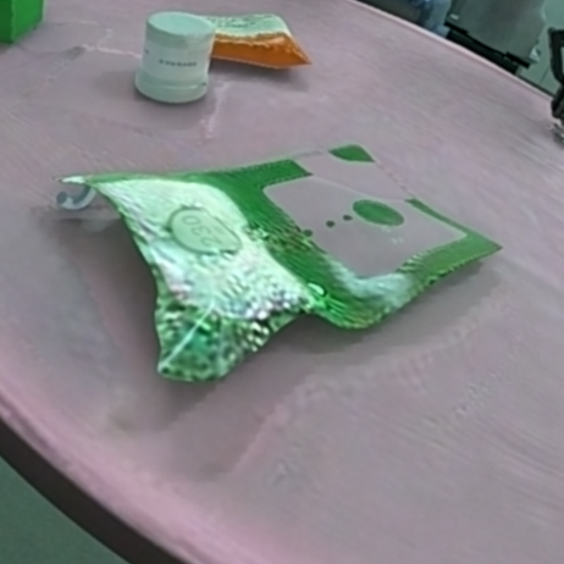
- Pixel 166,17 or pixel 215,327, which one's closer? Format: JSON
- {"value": "pixel 215,327"}
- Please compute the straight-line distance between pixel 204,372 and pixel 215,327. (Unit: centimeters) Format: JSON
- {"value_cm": 1.7}
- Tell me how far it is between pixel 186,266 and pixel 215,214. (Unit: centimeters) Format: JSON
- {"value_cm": 4.7}
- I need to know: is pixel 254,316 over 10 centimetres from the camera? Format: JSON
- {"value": true}
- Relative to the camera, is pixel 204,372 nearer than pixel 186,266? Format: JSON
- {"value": true}
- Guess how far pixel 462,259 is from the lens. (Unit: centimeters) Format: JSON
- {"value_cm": 23.7}
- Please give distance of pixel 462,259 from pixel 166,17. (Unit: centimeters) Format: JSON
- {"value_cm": 25.2}
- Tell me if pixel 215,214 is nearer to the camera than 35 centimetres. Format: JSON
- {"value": true}
